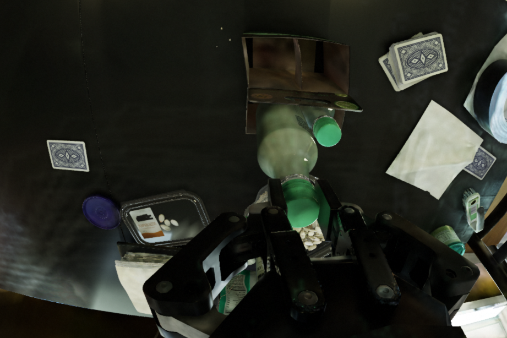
For alignment with the paper at (428, 157), what lateral step should the arm take? Answer: Approximately 0.301 m right.
How far past the fingertips, in the pointing direction, is the bottle carrier at (274, 66)? Answer: Something like 0.257 m.
Along the gripper's forward direction, how far do the fingertips have left to the paper at (428, 157)? Answer: The paper at (428, 157) is 0.274 m ahead.
Is my end effector aligned on the bottle carrier at (274, 66) inside 0.029 m? Answer: no
